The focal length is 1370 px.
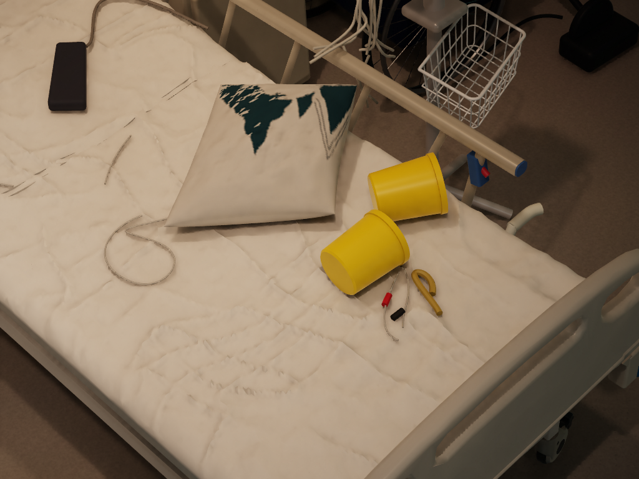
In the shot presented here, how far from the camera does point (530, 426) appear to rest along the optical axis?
2.591 meters

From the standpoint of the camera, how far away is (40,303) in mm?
2802

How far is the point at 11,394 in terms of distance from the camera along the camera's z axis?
3444mm

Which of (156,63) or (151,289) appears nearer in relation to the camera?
(151,289)

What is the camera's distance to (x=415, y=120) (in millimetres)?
4087

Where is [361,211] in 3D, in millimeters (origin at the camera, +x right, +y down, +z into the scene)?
(90, -60, 2937)

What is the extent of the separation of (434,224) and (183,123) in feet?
2.176

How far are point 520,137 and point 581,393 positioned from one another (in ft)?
4.733

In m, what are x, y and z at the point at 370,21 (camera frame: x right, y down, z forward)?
(0.117, -0.494, 3.101)

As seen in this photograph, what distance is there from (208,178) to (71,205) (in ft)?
1.120

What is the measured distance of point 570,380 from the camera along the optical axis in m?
2.623

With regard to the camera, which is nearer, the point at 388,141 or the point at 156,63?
the point at 156,63

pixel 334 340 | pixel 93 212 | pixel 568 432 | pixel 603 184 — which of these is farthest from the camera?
pixel 603 184

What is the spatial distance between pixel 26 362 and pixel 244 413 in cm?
111.1

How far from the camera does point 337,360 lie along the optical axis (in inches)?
104.75

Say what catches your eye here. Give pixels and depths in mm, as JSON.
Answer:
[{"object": "mustard brown bent rod", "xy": [428, 278], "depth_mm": 2773}, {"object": "black blocky equipment", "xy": [595, 53], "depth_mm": 4146}, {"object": "black rectangular box", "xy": [67, 72], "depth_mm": 3212}, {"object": "cushion", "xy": [297, 141], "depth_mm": 2877}, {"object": "yellow tub", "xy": [368, 249], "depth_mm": 2708}]

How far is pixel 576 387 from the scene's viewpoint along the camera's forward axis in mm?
2668

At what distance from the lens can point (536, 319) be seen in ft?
8.044
